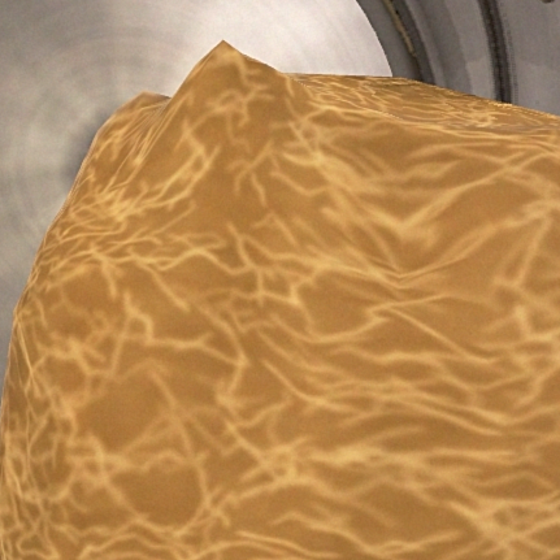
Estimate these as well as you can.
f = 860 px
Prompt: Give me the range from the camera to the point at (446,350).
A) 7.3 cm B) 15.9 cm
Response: A

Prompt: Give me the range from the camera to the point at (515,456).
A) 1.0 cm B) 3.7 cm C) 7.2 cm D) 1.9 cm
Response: C

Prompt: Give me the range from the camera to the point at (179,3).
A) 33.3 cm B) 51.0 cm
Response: A

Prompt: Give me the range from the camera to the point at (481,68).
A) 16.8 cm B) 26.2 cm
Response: B

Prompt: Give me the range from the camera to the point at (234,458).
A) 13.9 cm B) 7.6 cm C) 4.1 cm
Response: B

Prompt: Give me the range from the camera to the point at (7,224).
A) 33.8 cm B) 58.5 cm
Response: A

